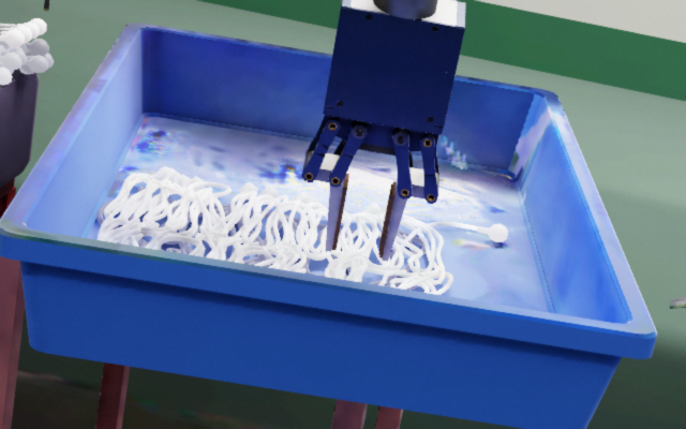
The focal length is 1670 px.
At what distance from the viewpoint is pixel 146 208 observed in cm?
131.9

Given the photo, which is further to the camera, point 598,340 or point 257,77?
point 257,77

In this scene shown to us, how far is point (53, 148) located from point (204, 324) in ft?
0.701

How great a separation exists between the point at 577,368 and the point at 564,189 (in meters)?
0.334

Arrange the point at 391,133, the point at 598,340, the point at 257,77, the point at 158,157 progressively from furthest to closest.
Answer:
1. the point at 257,77
2. the point at 158,157
3. the point at 391,133
4. the point at 598,340

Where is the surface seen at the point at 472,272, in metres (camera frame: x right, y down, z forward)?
(0.103, 0.046, 1.331)

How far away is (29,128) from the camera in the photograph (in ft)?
4.927

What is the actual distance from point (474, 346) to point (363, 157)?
1.806ft

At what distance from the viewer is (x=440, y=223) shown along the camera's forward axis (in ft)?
4.606

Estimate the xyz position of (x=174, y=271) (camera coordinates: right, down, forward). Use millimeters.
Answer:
(-103, 35, 1025)

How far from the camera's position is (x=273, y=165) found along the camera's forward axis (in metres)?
1.512

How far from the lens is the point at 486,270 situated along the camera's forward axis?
1.341 metres

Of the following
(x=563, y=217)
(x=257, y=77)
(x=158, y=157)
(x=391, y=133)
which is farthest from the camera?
(x=257, y=77)

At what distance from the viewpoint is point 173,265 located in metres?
1.024

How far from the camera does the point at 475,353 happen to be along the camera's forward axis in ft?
3.468

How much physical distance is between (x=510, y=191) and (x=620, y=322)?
0.487m

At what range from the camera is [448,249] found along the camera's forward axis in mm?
1375

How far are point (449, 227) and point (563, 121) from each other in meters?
0.163

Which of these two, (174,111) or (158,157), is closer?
(158,157)

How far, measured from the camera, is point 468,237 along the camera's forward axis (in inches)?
55.58

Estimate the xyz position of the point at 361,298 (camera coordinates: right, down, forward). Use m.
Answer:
(0.012, 0.052, 1.029)

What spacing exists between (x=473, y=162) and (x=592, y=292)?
450 mm

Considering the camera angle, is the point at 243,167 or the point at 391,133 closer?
the point at 391,133
